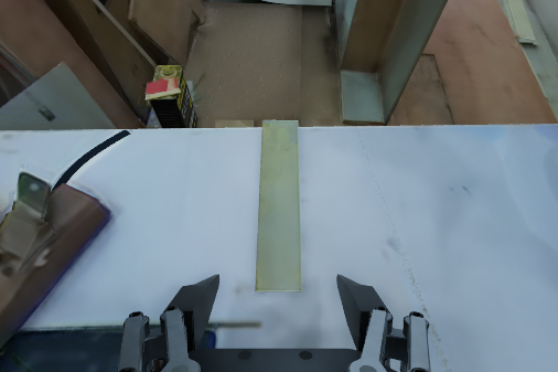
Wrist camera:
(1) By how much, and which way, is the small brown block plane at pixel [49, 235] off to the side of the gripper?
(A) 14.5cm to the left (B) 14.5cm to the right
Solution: (A)
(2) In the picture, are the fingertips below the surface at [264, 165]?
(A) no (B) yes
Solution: (B)
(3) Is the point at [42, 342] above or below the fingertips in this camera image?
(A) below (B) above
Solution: (A)
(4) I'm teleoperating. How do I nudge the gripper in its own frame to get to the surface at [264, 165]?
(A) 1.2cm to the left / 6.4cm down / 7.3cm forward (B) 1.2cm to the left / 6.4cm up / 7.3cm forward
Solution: (B)
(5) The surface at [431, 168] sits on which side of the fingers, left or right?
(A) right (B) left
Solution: (A)
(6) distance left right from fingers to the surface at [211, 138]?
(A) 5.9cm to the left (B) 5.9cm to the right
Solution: (A)
